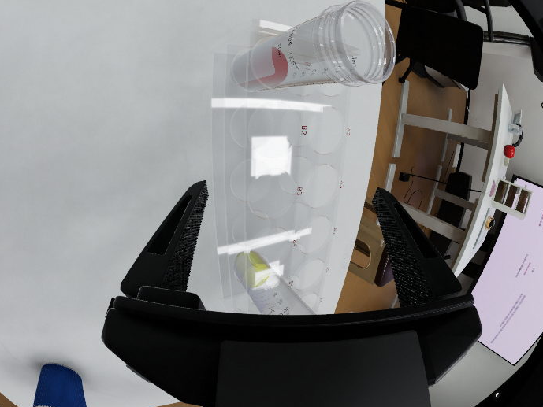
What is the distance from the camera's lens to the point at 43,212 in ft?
0.383

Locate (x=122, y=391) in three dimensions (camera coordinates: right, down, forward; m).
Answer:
(-0.201, 0.254, 0.203)

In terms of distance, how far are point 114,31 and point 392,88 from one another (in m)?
1.504

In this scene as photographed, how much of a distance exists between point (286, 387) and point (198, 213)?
9.0cm

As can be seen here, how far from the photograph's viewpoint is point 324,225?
0.857 feet

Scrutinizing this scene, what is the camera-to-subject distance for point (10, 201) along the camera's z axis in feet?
0.321

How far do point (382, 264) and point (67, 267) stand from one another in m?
1.087

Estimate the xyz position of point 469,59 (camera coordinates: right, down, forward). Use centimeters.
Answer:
(60.9, -44.4, 45.2)

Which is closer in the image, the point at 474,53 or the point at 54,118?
the point at 54,118

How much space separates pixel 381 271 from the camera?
0.983m

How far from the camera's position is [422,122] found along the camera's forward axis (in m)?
1.174

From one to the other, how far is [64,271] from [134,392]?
8.56 inches

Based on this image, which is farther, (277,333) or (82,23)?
(82,23)

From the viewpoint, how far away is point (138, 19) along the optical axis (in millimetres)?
107

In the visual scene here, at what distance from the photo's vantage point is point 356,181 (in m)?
0.263

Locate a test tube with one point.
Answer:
(351, 47)

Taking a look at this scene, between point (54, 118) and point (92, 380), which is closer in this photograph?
point (54, 118)

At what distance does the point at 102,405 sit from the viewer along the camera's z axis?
0.633 ft
